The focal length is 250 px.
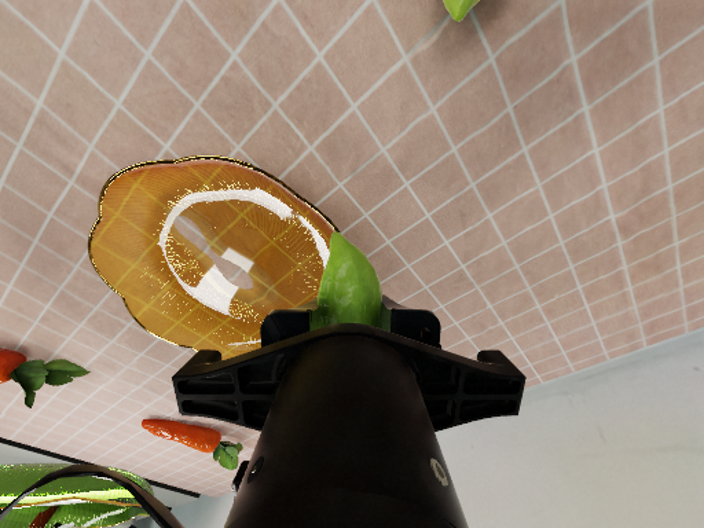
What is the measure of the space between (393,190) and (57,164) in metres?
0.300

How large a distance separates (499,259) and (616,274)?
0.143 meters

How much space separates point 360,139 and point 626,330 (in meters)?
0.435

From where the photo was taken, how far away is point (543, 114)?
0.647 feet

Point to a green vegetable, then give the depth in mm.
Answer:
[338, 289], 140 mm

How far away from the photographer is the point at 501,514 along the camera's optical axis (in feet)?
1.126

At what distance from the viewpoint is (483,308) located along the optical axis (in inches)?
12.24

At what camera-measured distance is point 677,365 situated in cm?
33.0

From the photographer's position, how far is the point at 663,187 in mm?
229

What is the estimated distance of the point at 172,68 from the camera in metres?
0.180

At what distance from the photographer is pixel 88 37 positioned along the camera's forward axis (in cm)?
17.1

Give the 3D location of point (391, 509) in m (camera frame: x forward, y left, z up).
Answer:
(0.043, -0.007, -0.043)

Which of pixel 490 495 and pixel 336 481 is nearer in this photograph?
pixel 336 481

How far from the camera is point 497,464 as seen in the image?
1.249ft

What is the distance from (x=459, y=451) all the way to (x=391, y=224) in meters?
0.427

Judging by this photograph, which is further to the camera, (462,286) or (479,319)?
(479,319)

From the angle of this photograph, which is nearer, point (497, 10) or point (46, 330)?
point (497, 10)

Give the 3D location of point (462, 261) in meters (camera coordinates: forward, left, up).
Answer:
(0.274, -0.124, 0.002)

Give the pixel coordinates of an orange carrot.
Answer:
(29, 377)
